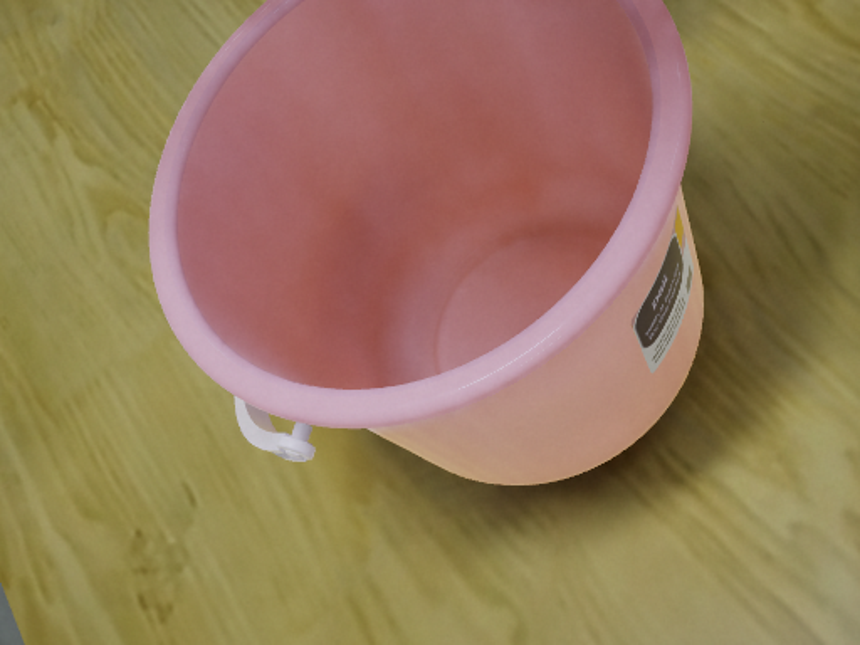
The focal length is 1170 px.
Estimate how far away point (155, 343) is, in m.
0.661
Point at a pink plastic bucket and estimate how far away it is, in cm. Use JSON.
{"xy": [496, 247], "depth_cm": 59.1}
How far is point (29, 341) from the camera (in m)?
0.701
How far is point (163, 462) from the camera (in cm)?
62.5
